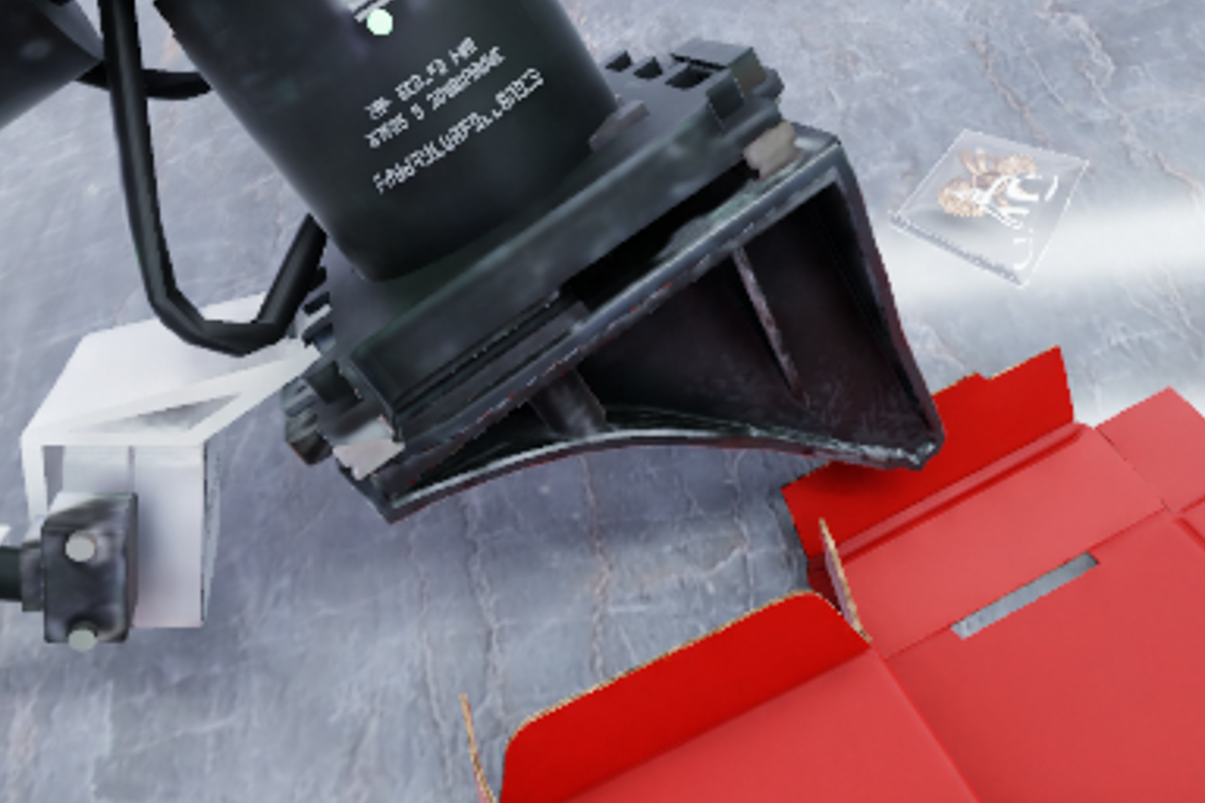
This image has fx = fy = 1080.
Q: I'm about to grab the small clear zip bag at (999, 224). How wide is it in m? Format: JSON
A: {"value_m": 0.039}
